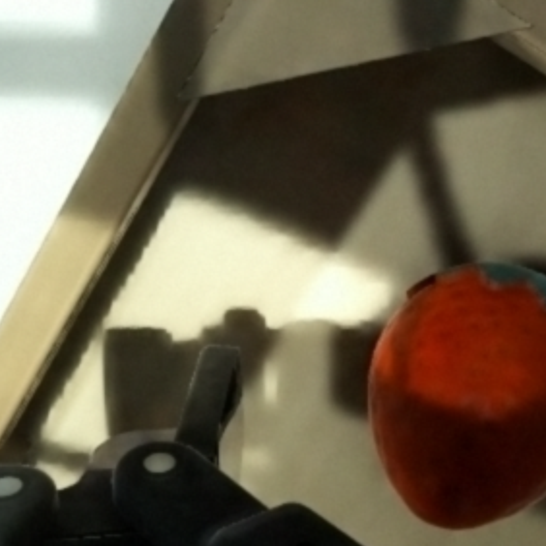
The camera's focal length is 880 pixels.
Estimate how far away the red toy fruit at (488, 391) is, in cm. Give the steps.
Actual size ~ 4.4 cm
Opposite edges: (447, 269), (527, 507)
Apparent size = sqrt((527 - 447)**2 + (507 - 269)**2) = 251 px
Distance from the camera = focal length * actual size / apparent size = 880 * 4.4 / 251 = 15.4 cm
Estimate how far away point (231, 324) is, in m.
0.186
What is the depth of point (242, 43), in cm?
12.1
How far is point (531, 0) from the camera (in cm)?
11.9
